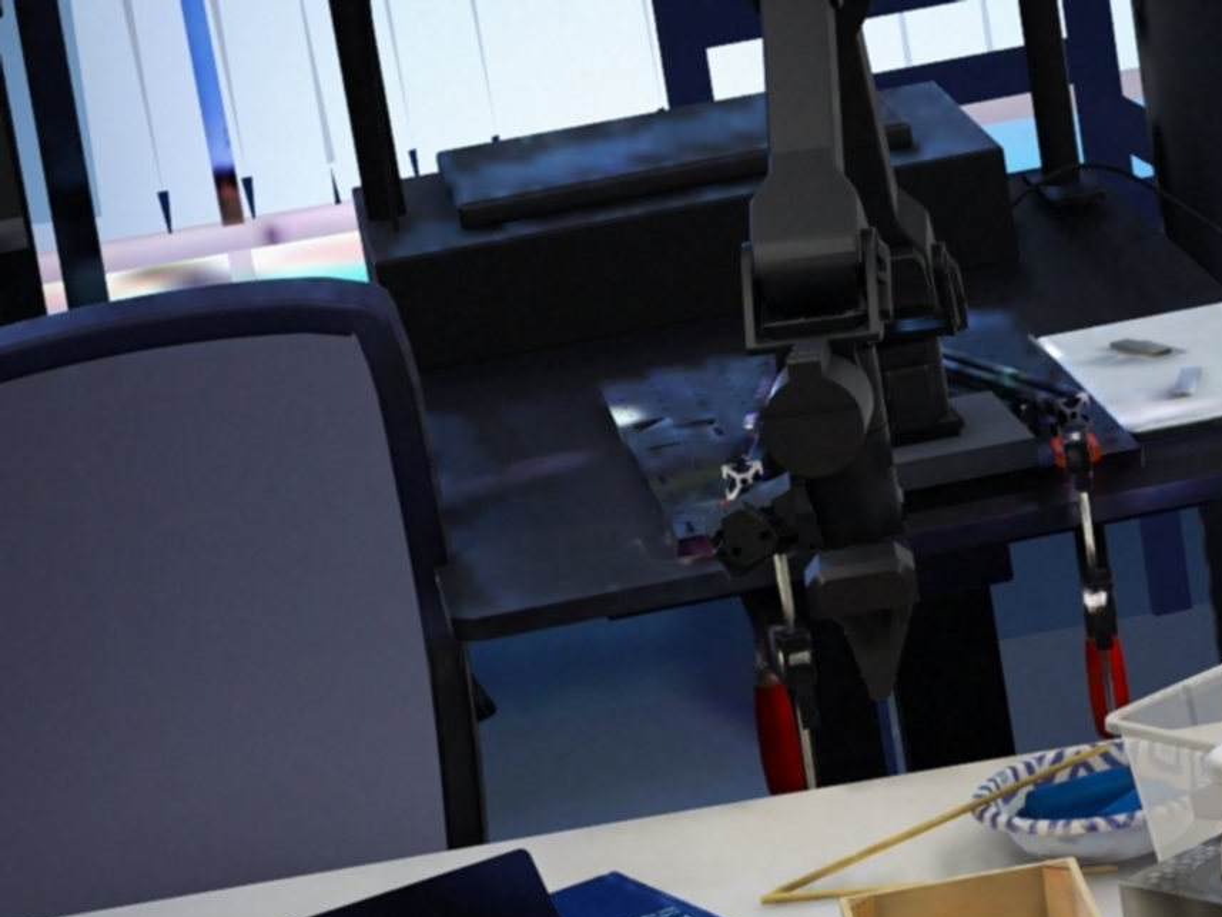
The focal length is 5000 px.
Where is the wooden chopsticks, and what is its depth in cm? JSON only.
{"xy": [953, 813], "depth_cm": 291.8}
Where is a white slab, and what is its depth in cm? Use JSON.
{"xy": [1214, 351], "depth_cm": 339.5}
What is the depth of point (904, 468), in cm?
314.5
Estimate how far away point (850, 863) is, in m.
2.923
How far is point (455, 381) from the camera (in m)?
3.693
